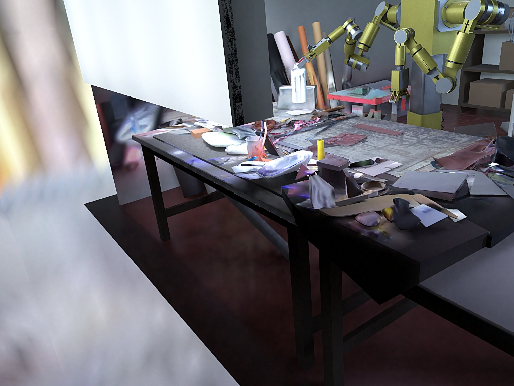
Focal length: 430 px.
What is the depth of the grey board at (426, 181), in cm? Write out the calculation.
Physical size ≈ 22.6 cm
Edges: (397, 180), (461, 183)
Size in the image = sqrt((461 - 397)^2 + (183 - 180)^2) = 64 px
Distance = focal length * physical size / size in the image = 430 * 22.6 / 64 = 151.8 cm
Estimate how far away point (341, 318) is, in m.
1.59
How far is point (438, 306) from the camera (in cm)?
113.4
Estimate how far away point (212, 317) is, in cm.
222.4
